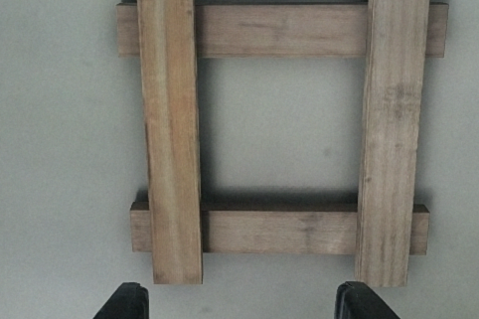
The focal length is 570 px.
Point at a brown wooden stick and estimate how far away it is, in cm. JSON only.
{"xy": [165, 55], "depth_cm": 18.6}
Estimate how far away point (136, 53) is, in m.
0.194
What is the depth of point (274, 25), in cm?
19.0
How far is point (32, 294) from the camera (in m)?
0.230
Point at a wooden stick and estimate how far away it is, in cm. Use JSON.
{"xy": [256, 228], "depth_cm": 21.1}
